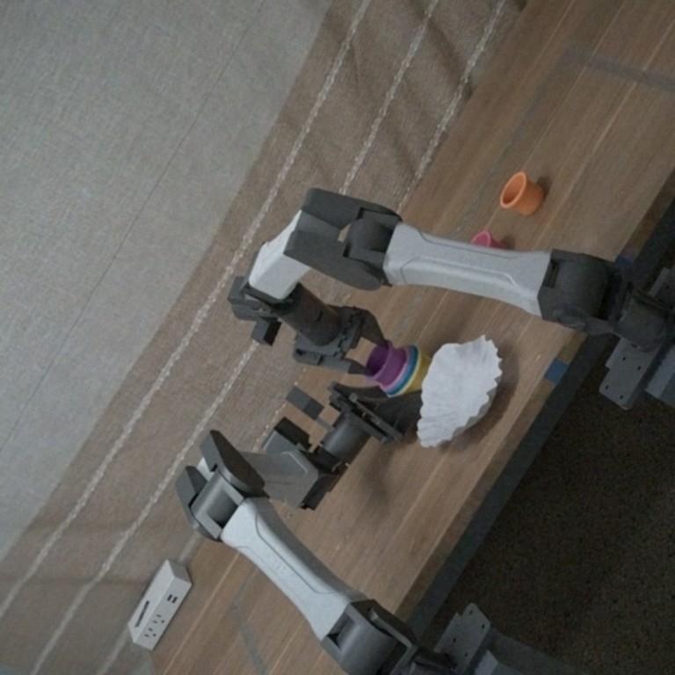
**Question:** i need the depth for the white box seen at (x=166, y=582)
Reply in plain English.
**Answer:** From the viewpoint of this photo, the white box seen at (x=166, y=582) is 275 cm away.

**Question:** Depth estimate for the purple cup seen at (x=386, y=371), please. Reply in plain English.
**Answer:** The camera depth at the purple cup seen at (x=386, y=371) is 228 cm.

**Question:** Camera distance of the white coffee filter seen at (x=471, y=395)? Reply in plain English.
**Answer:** The range from the camera to the white coffee filter seen at (x=471, y=395) is 219 cm.

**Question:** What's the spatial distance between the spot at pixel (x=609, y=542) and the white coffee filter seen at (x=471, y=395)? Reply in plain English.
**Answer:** The white coffee filter seen at (x=471, y=395) lies at a distance from the spot at pixel (x=609, y=542) of about 123 cm.

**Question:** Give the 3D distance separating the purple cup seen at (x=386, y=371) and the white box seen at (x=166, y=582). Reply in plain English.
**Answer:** A straight line from the purple cup seen at (x=386, y=371) to the white box seen at (x=166, y=582) would be 71 cm long.

